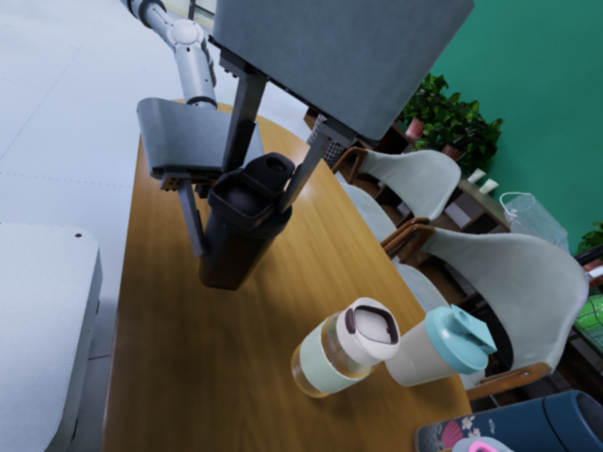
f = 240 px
Q1. Of the black shaker lid at 246,196 and the grey chair at 520,288, which one is farther from the camera?
A1. The grey chair.

Q2. Depth estimate for pixel 208,397, please.
A2. 11.6 in.

Q3. From where the camera stands, is the clear bottle at 321,375 or pixel 16,333 closer?
A3. The clear bottle at 321,375.

Q4. How far is the potted plant at 466,118 from me, looking through this camera?
A4. 58.0 in.

Q5. For pixel 565,173 and the black shaker bottle at 230,260, which is farther from the camera?
A5. Pixel 565,173.

